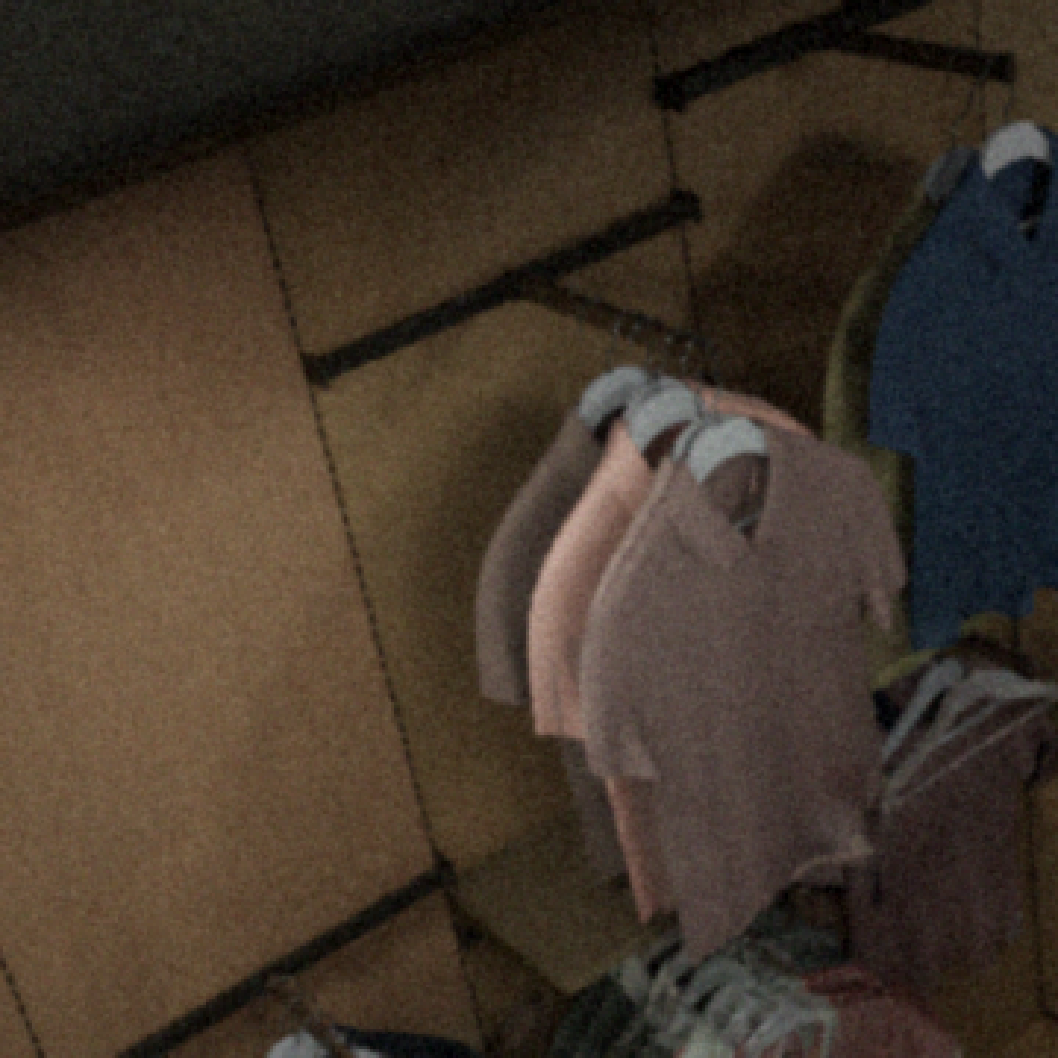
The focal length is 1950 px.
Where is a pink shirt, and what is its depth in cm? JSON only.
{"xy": [750, 703], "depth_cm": 241.5}
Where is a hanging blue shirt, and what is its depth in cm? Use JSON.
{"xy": [971, 348], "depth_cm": 252.2}
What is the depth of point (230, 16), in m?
2.29
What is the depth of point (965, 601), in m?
2.75
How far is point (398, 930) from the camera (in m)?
2.74
